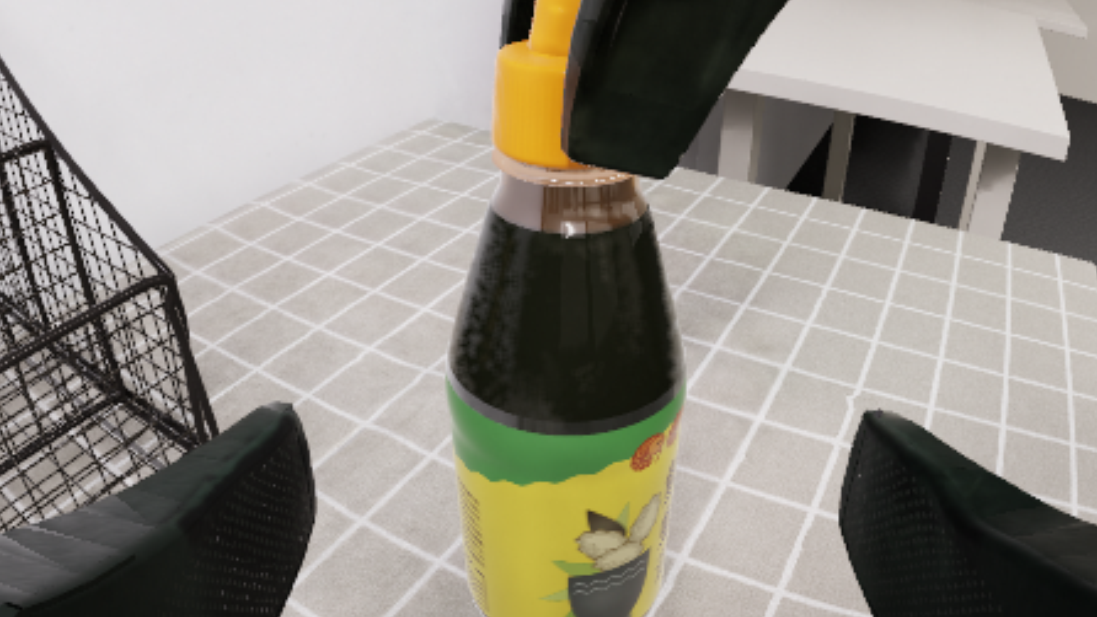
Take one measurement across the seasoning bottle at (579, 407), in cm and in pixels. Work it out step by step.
Real span ~ 5.2 cm
Opposite edges: (445, 390), (680, 421)
Apparent span = sqrt((680 - 445)**2 + (421 - 390)**2) = 237 px
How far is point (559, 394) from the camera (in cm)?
15.1
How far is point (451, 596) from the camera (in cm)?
25.7
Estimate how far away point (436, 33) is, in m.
0.721
